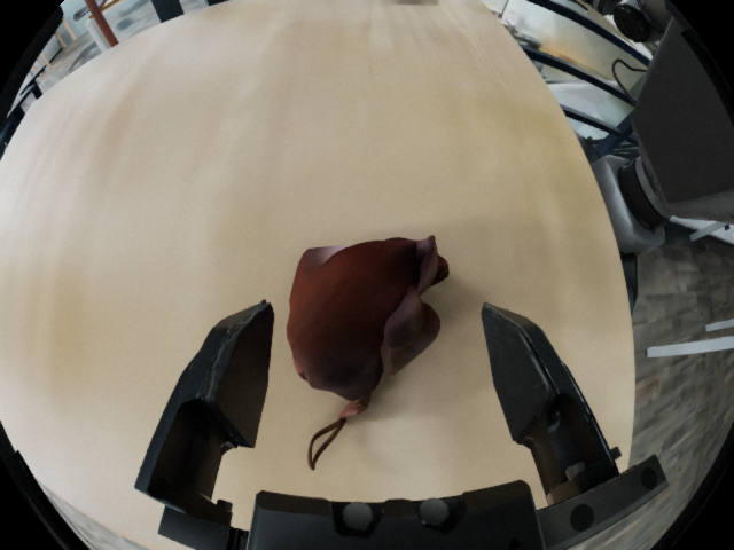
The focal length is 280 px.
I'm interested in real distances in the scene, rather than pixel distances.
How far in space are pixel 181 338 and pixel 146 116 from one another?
0.267 meters

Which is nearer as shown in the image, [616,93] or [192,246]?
[192,246]

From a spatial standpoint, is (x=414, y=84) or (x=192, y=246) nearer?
(x=192, y=246)

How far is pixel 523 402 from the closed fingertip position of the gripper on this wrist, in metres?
0.061

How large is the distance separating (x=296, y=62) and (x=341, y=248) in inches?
9.77

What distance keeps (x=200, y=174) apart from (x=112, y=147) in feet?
0.546

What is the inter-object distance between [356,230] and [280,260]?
55 millimetres

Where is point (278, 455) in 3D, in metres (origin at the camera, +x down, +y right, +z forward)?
(0.117, -0.058, 0.151)

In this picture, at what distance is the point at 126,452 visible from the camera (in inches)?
5.39

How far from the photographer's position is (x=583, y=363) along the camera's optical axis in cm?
17.4

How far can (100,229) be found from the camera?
0.183 metres

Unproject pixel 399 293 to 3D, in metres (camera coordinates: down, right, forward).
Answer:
(0.008, 0.013, 0.113)

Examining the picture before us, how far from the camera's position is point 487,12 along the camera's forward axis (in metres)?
0.318

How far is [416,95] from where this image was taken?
0.757 feet

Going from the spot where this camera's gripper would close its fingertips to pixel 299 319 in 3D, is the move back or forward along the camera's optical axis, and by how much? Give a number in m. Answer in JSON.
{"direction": "forward", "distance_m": 0.017}

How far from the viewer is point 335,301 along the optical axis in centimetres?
11.6

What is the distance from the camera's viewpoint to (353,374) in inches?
4.66

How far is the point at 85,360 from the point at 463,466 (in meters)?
0.321

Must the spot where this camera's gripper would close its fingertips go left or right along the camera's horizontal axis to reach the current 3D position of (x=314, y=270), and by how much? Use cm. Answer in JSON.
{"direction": "left", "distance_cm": 2.9}

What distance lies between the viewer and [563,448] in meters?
0.048

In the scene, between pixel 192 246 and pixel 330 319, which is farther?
pixel 192 246

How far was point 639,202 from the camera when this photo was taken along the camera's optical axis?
212 mm

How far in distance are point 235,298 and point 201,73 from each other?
0.943 feet

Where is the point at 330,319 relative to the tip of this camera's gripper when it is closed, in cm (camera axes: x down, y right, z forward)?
(0.6, -1.9, 1.2)

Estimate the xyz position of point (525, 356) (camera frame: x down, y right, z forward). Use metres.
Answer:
(0.023, 0.045, 0.069)

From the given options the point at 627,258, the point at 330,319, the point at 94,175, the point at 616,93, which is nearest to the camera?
the point at 330,319

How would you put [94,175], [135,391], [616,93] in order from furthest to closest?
[616,93] → [94,175] → [135,391]
